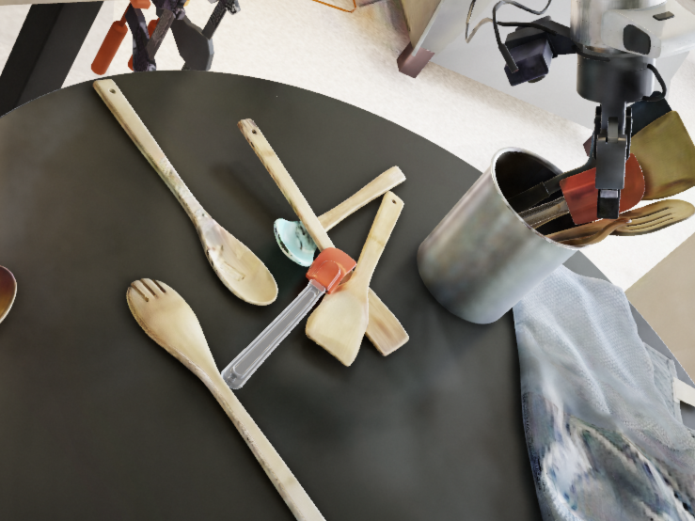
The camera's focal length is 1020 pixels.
Camera-to-slotted wooden spoon at pixel [664, 218] range?
a: 22 inches b: 43 inches
b

Give me the direct distance from the teal spoon at pixel [394, 174] to the brown wooden utensil at pixel [576, 242].
a: 10 inches b: 5 inches
a

Is the brown wooden utensil at pixel [576, 242] more remote from the camera than the teal spoon at pixel [394, 174]?
a: No b: Yes
a

Order point [576, 217] and the wooden spork at pixel [175, 323] by distance to the camera: which is closest?
a: point [576, 217] b: the wooden spork at pixel [175, 323]
b

Tell me how far into the scene point [147, 261] sits, measured from the camera.
a: 38 inches b: 18 inches c: 80 inches
a

